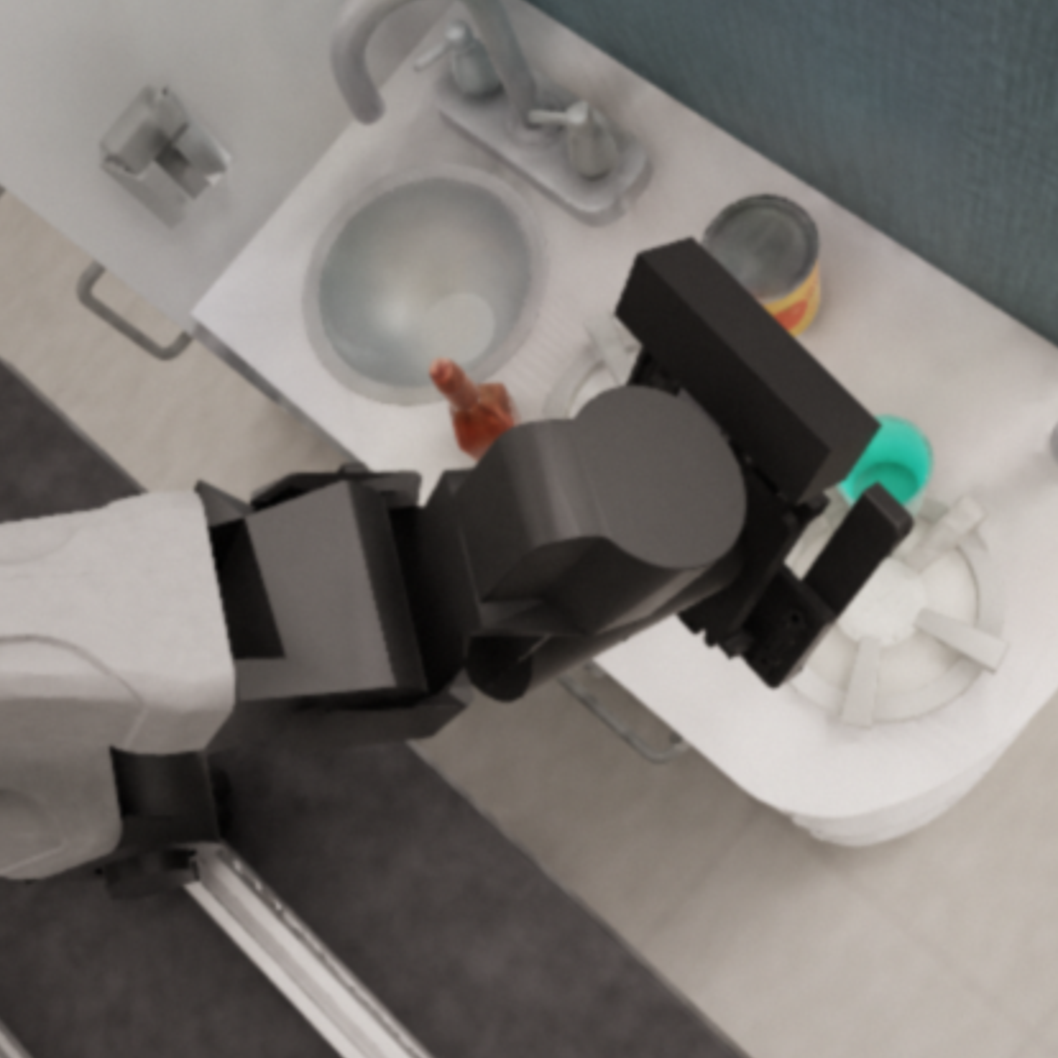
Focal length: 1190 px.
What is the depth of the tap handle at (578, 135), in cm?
69.0
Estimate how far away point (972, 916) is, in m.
1.07
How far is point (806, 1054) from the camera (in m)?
1.08
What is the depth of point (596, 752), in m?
1.17
